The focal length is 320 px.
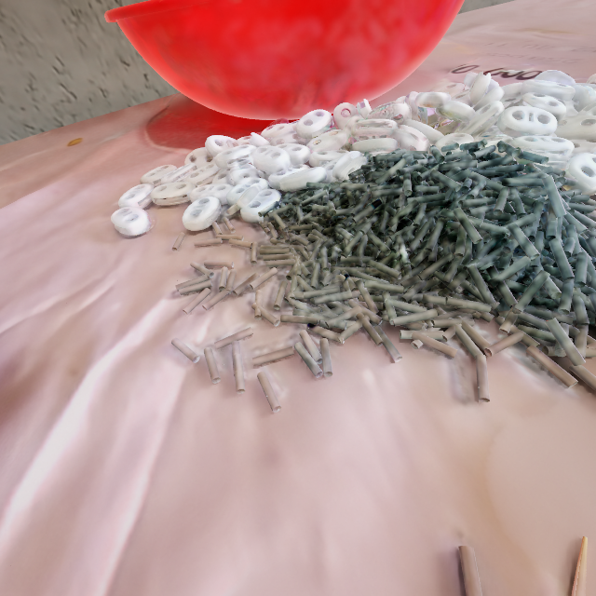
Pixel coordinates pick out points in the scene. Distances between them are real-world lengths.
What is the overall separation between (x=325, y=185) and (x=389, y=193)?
3.0 centimetres

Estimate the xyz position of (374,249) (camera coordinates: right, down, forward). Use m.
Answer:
(0.025, -0.016, 0.107)

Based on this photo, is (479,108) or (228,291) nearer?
(228,291)

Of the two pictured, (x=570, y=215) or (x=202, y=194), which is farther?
(x=202, y=194)

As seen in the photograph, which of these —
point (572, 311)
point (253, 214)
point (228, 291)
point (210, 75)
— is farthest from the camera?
point (210, 75)

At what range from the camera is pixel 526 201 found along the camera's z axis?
9.2 centimetres

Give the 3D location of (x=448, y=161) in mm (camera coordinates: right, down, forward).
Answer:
(53, -48, 114)

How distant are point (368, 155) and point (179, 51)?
12.3 centimetres

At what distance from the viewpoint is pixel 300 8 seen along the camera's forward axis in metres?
0.150

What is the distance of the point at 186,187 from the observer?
0.161 meters

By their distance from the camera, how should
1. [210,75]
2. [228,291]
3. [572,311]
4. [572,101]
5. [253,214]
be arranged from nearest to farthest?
[572,311], [228,291], [253,214], [572,101], [210,75]

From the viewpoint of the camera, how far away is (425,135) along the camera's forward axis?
0.503 feet

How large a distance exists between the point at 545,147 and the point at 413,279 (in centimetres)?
9.2

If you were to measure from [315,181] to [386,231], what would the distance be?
47 millimetres

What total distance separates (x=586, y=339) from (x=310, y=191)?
0.348 ft

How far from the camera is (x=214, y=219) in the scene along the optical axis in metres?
0.143

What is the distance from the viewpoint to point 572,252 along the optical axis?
0.085 m

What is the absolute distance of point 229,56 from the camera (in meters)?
0.171

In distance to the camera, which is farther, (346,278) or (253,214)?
(253,214)

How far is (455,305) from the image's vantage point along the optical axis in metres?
0.085

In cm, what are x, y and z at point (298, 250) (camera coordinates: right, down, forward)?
(0.0, -1.8, 12.0)

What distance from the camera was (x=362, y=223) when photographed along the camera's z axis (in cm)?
10.8

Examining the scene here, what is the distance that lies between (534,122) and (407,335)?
0.404 feet
